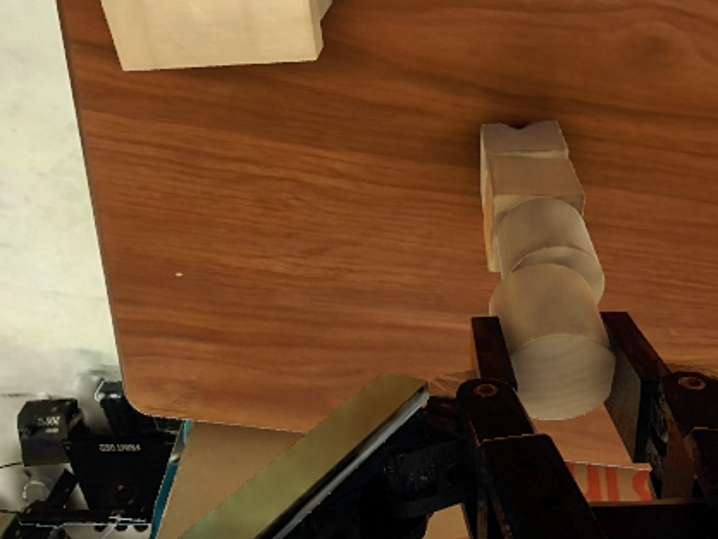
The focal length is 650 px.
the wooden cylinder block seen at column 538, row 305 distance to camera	15.3 cm
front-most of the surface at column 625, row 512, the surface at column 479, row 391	the surface at column 625, row 512
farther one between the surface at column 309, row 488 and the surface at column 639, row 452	the surface at column 639, row 452
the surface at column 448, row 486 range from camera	12.1 cm
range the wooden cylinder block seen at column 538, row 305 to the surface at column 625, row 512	6.7 cm
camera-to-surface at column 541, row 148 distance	22.4 cm
